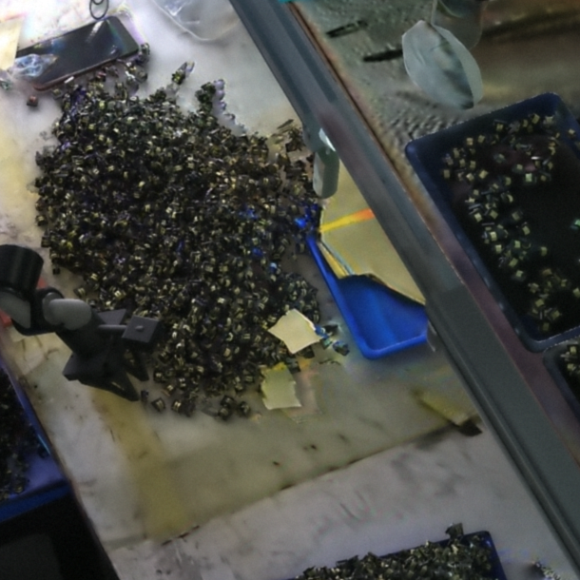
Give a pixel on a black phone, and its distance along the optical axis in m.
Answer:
(87,54), 4.081 m

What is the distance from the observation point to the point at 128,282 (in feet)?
12.576

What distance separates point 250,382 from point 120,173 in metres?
0.347

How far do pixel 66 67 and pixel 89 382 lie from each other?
0.557 meters

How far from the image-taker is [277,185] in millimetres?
3957

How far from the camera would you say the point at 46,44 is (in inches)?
160.92

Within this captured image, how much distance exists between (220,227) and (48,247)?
23.2 centimetres

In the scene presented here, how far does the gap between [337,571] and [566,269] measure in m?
0.497

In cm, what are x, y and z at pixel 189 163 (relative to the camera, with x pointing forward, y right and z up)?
(389.2, -13.5, 17.1)

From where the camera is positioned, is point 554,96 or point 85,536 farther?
point 85,536

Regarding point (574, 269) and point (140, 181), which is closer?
point (574, 269)

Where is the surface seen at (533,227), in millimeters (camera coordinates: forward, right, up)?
(3479, 293, 75)

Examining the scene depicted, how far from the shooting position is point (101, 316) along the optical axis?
12.263 feet

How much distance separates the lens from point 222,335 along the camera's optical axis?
12.415ft

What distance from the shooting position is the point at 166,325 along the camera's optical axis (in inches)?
149.89

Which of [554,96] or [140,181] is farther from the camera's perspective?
[140,181]

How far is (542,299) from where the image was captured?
3.435 meters

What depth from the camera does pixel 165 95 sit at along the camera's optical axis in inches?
159.26

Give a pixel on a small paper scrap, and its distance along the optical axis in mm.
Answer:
(293, 333), 3800 mm
